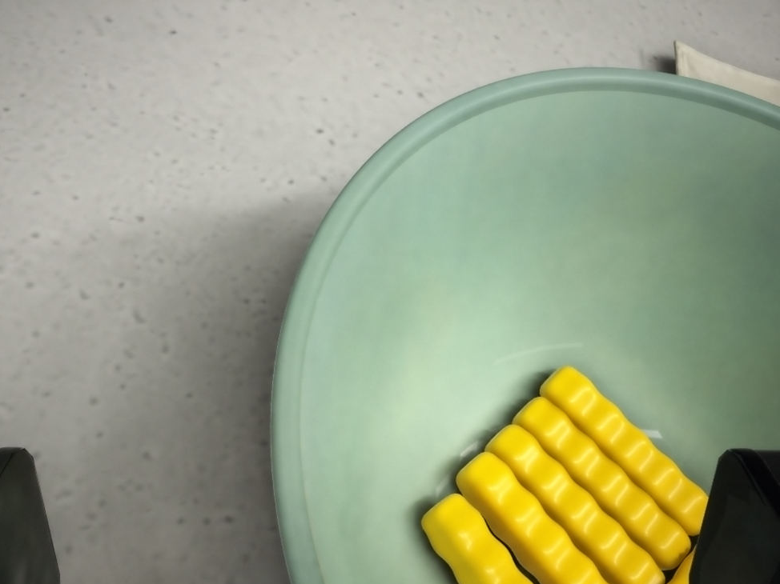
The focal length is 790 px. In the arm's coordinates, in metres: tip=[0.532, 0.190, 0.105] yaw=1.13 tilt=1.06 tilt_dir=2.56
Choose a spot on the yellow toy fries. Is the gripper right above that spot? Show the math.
Yellow toy fries: pixel (673, 495)
Where the gripper would land: (316, 554)
Gap right in the image ≈ 0.101 m
Gap up in the image ≈ 0.030 m
Image right, in the arm's axes = (cos(yaw), sin(yaw)) = (cos(1.13), sin(1.13)) = (0.427, 0.904)
Image up, in the arm's axes = (-sin(yaw), cos(yaw)) = (-0.904, 0.427)
Move = gap right * image right + gap up * image up = 0.101 * (0.427, 0.904) + 0.030 * (-0.904, 0.427) = (0.016, 0.104) m
Goal = tip + move = (0.532, 0.190) + (0.016, 0.104) = (0.548, 0.294) m
Length of the move = sqrt(0.016^2 + 0.104^2) = 0.105 m
Lined up (within 0.02 m)? 0.105 >= 0.02, so no
